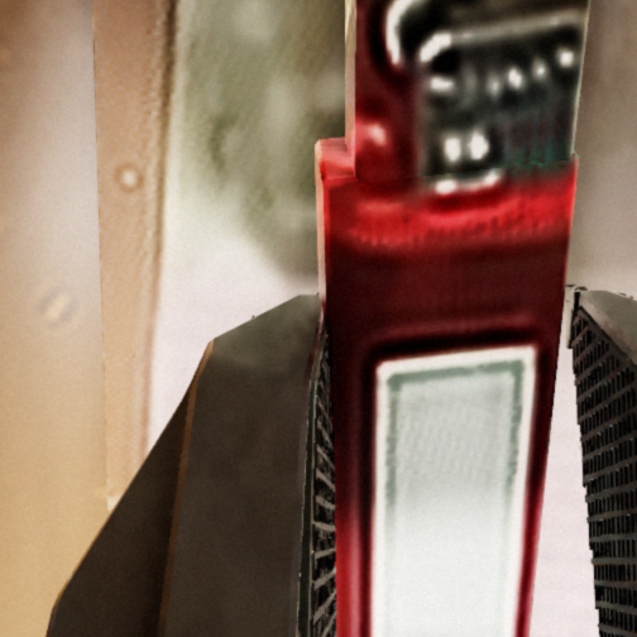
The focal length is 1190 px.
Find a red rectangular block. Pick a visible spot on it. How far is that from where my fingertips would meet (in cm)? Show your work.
Where the fingertips would meet: pixel (432, 313), depth ≈ 10.4 cm
Red rectangular block: pixel (418, 229), depth ≈ 8.8 cm
Ahead = object depth − fingertip depth = 8.8 − 10.4 = -1.6 cm
Right of the fingertips ≈ -0.2 cm
Down from the fingertips ≈ -0.4 cm
Straight-line distance = √(ahead² + right² + down²) = √((-1.6)² + (-0.2)² + (-0.4)²) = 1.7 cm
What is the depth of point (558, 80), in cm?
8.3
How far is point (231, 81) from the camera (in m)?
0.103
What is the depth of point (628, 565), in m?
0.080
